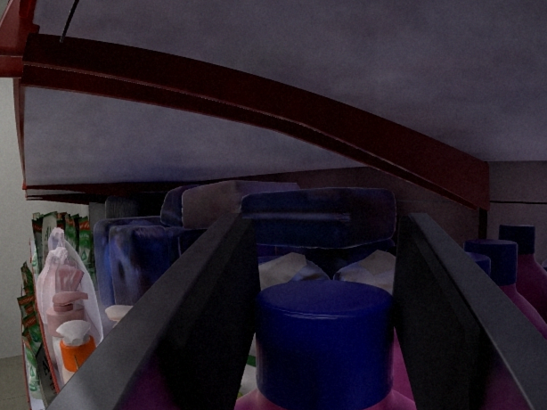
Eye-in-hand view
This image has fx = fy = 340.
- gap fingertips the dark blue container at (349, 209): 341 millimeters.
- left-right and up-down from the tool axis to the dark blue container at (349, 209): Right 30 millimeters and down 94 millimeters.
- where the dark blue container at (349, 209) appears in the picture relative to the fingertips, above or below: Above.
